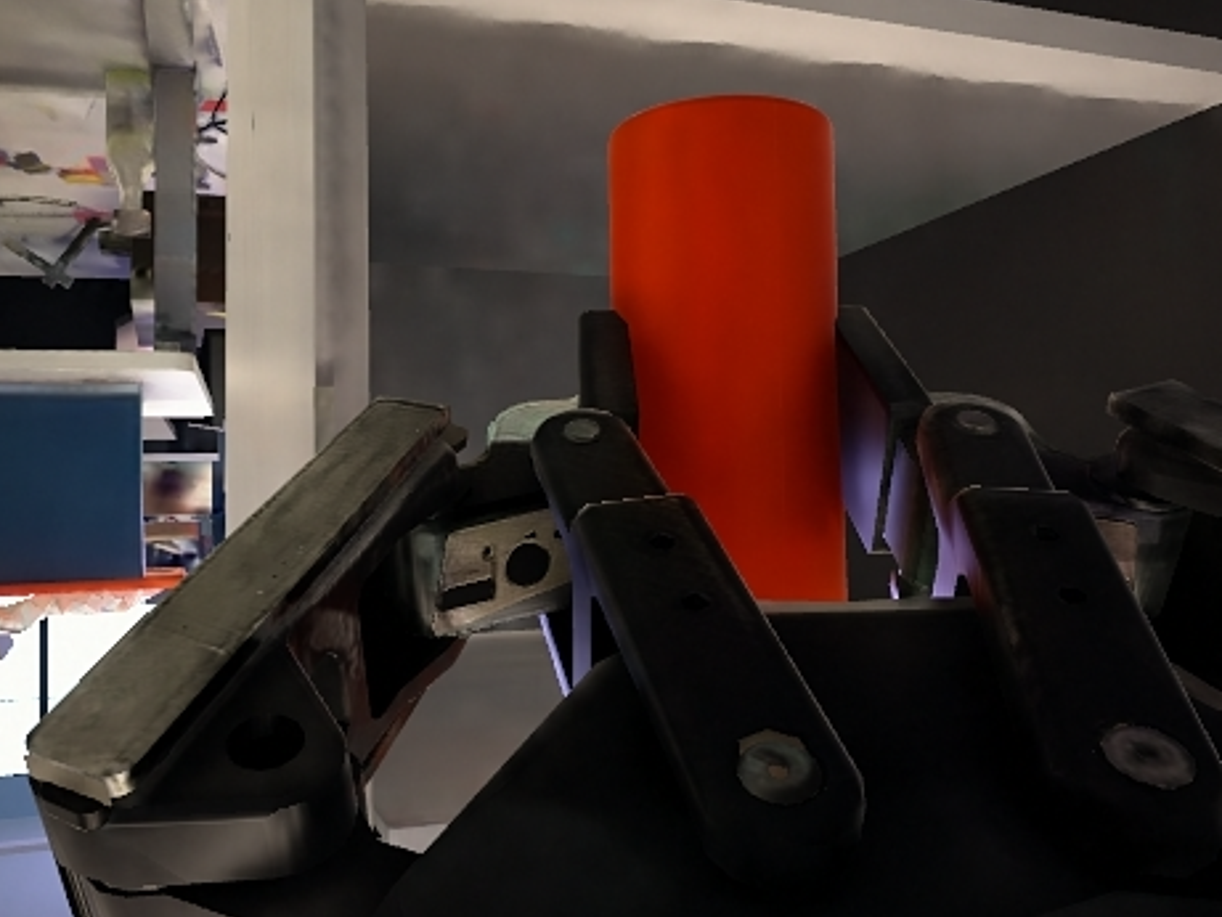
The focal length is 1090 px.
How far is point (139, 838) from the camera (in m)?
0.079
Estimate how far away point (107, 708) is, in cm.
8.2
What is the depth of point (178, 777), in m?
0.080
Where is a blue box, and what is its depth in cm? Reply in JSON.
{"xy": [3, 491], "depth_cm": 143.6}
